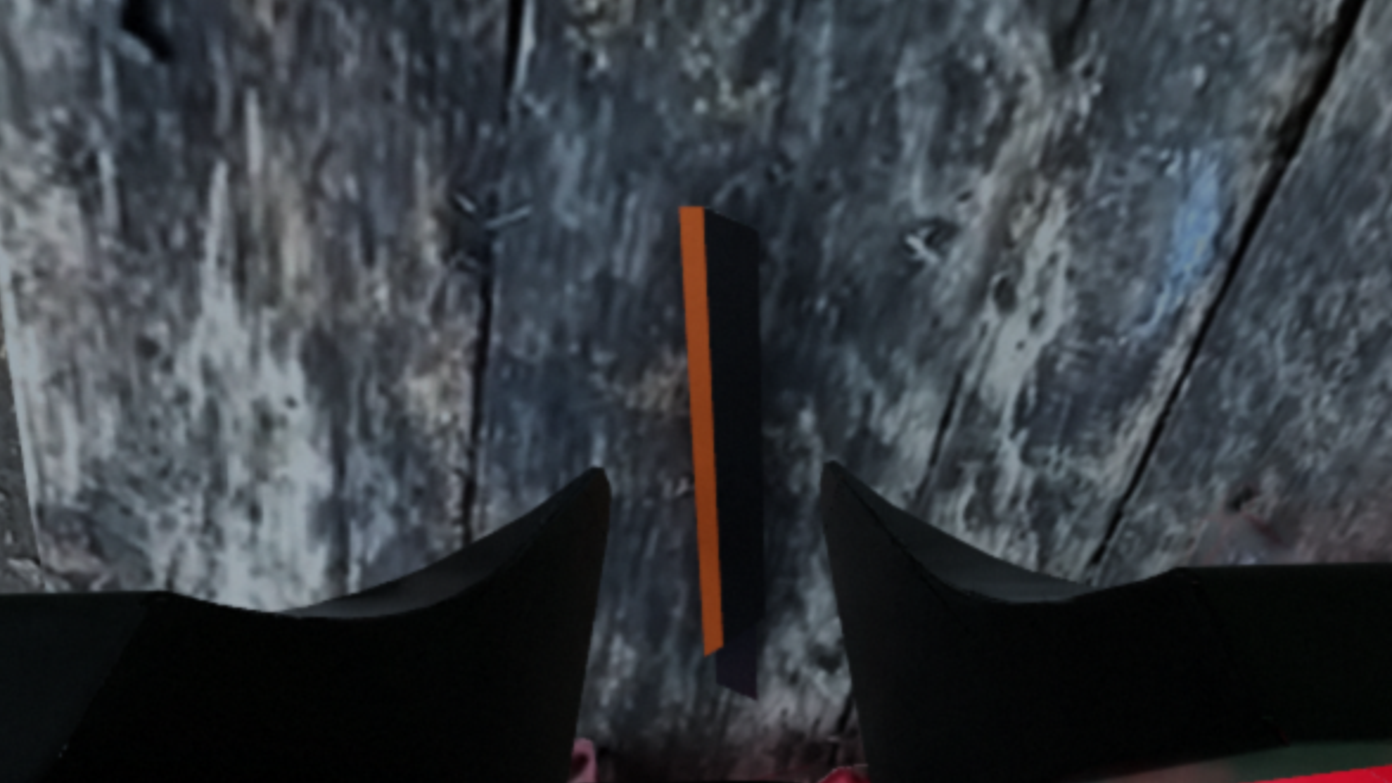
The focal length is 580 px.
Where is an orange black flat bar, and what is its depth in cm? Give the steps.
Position in the image: (719, 497)
Opposite edges: (718, 211), (745, 694)
Size in pixels = √((745 − 718)² + (694 − 211)²) = 484 px
Actual size ≈ 15.1 cm
Distance = focal length × actual size ÷ size in pixels = 580 × 15.1 ÷ 484 = 18.1 cm
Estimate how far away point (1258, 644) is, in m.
0.033
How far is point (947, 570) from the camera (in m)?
0.080
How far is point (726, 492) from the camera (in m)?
0.172
